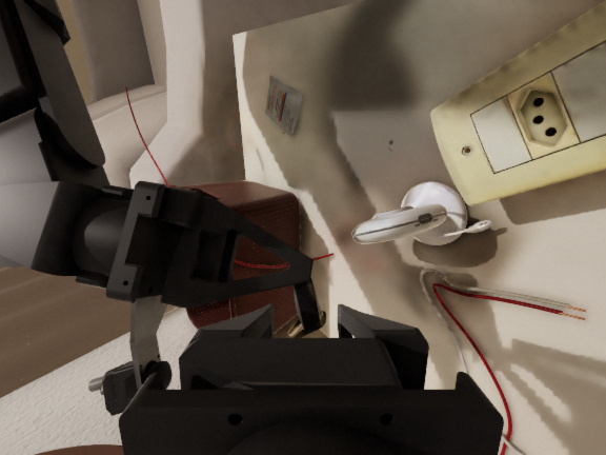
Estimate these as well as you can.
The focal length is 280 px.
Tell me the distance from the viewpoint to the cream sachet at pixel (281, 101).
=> 402mm
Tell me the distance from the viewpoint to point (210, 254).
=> 170mm
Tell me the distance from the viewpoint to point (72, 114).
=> 210mm
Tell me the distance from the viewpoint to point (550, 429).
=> 253mm
